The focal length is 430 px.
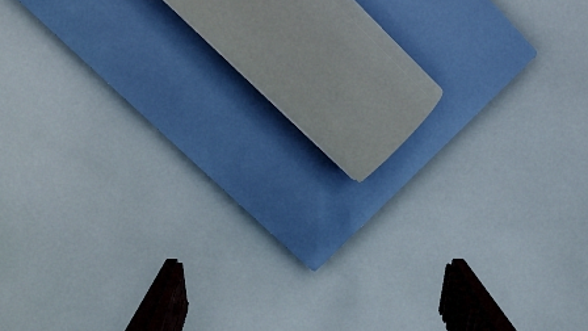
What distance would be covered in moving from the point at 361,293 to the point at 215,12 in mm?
154

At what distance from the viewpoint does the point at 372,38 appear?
170 millimetres

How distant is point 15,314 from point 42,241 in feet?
0.147

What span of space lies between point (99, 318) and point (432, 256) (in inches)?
7.05

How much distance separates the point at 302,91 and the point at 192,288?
122 millimetres

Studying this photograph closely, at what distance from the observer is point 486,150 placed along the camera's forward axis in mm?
213

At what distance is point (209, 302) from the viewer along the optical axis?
225mm

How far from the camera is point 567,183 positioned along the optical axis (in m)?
0.215

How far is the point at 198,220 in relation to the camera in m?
0.218

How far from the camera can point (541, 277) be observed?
223mm

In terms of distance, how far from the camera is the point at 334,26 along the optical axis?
167 millimetres

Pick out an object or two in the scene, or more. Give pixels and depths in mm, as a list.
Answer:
- glasses case (361,121): 170 mm

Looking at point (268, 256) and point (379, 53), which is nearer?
point (379, 53)

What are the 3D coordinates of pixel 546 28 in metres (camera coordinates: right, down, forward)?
(0.120, -0.065, 0.204)

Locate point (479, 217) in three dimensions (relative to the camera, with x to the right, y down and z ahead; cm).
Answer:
(9.5, 2.6, 21.8)

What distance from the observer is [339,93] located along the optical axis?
0.169 m

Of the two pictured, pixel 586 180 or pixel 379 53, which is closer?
pixel 379 53

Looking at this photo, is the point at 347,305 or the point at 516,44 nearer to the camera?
the point at 516,44
